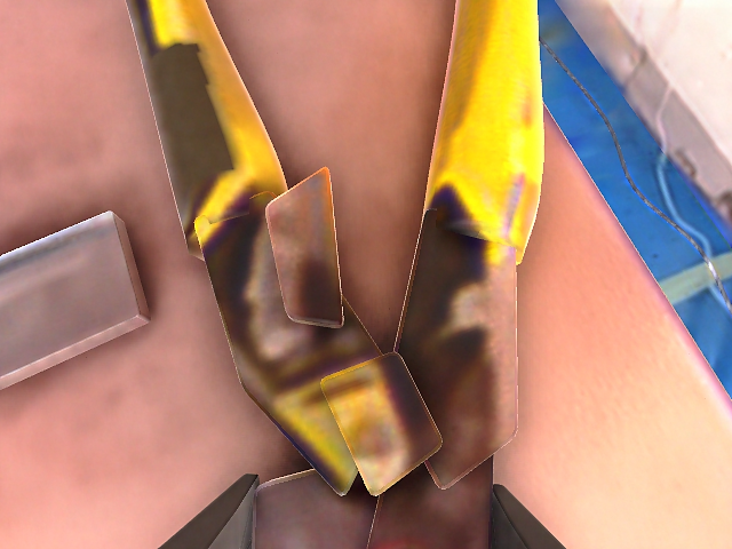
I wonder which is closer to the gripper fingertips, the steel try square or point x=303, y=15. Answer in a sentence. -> Out of the steel try square and point x=303, y=15, the TCP is closer to the steel try square.
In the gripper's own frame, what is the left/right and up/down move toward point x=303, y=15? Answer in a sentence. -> To center point x=303, y=15 on the tool axis, the gripper moves 1.0 inches left and 4.1 inches up.
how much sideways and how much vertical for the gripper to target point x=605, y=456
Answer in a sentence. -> The lateral and vertical move bringing the gripper in line with point x=605, y=456 is 2.2 inches right and 0.0 inches up.
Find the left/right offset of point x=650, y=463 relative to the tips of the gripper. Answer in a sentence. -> To be in line with point x=650, y=463, the fingertips should slide 2.6 inches right.
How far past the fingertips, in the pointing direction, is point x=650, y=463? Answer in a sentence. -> In the gripper's forward direction, the gap from the tips to point x=650, y=463 measures 0.6 inches.
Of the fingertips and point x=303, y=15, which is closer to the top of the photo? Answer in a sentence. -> Point x=303, y=15 is nearer the top of the photo than the fingertips.
